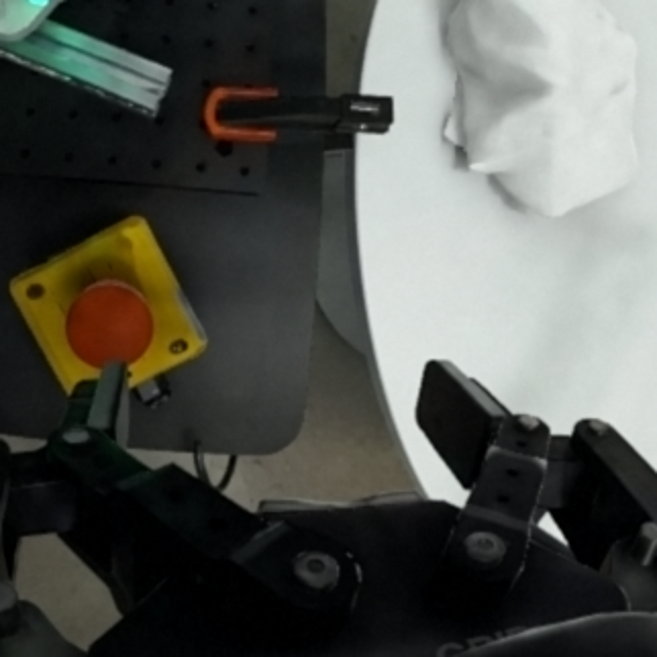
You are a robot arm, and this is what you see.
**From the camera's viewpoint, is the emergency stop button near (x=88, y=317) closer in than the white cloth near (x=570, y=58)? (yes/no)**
Yes.

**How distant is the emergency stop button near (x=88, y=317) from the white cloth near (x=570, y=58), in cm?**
Roughly 38.9 centimetres.

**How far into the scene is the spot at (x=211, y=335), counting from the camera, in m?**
Roughly 0.337 metres.

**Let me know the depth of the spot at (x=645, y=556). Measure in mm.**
Roughly 94 millimetres.

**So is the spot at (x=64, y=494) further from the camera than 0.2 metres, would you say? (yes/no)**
No.

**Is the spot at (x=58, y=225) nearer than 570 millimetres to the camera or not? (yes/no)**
Yes.

